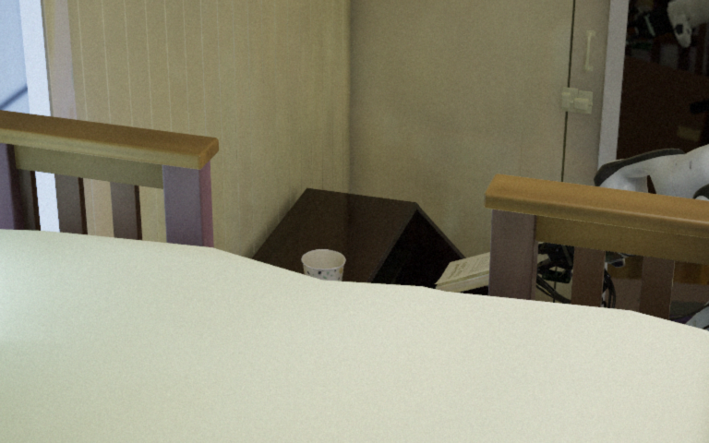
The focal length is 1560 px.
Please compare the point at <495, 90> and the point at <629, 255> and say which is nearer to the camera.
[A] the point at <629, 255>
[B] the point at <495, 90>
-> [A]
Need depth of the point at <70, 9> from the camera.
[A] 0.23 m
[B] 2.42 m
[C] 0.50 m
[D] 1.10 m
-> [B]
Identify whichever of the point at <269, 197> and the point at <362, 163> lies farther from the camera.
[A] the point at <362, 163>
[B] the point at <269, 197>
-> [A]
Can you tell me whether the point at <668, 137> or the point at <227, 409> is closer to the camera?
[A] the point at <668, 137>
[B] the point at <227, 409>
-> [B]
